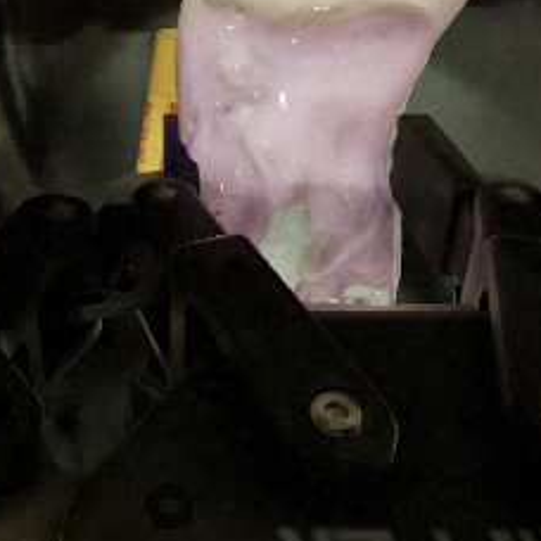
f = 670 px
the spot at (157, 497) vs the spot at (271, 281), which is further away Of the spot at (157, 497) and the spot at (271, 281), the one with the larger depth is the spot at (271, 281).
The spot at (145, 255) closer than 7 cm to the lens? No
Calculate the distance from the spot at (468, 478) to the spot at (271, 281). The actual distance between the spot at (468, 478) and the spot at (271, 281) is close to 3.2 cm.
